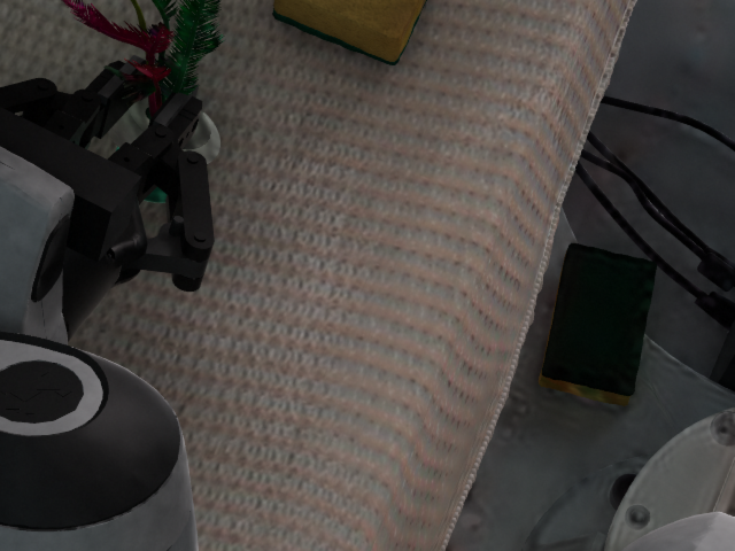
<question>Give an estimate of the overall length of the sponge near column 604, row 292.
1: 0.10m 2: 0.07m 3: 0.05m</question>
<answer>1: 0.10m</answer>
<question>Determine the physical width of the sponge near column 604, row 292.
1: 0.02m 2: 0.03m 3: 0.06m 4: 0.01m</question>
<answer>3: 0.06m</answer>
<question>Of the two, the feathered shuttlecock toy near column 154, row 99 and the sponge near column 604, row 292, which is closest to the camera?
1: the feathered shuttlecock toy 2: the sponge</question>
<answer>1: the feathered shuttlecock toy</answer>
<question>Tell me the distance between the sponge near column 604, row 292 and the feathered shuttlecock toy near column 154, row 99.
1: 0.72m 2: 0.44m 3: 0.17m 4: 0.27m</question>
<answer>1: 0.72m</answer>
